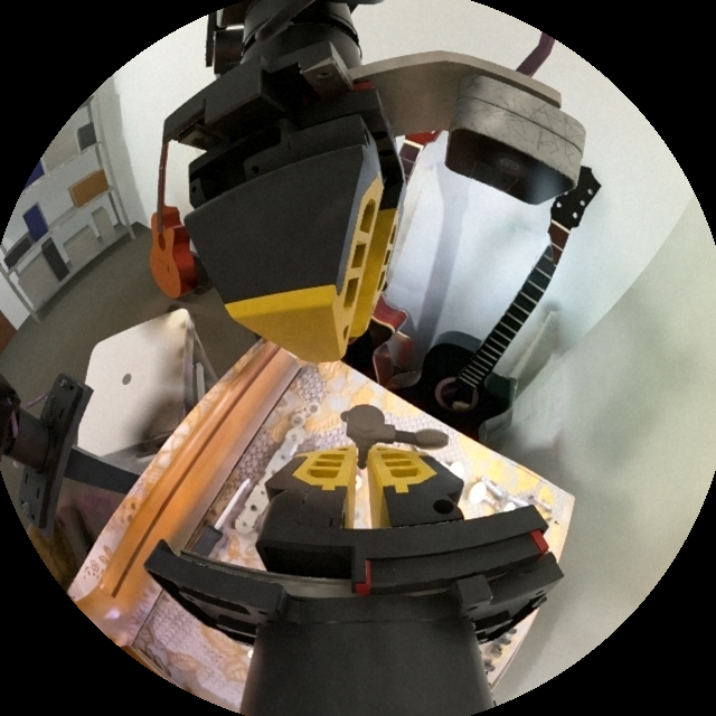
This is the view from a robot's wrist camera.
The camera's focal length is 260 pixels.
- distance from camera to point (x=96, y=401)?
- I'd estimate 38.8cm.
- Between the black acoustic guitar at (x=449, y=368) and point (x=367, y=355), which is further from where the shot was taken?
- Point (x=367, y=355), it's more distant.
- What's the range from the camera to point (x=339, y=519)?
- Depth: 5.2cm.
- From the camera's viewpoint, is point (x=291, y=374) closer in than point (x=483, y=386)? Return a boolean.
- True
- Compute the depth of point (x=352, y=341) in camera coordinates.
- Estimated at 74.0cm.
- How far away from the viewer does point (x=97, y=359) sit?
- Point (x=97, y=359) sits about 44.2cm away.
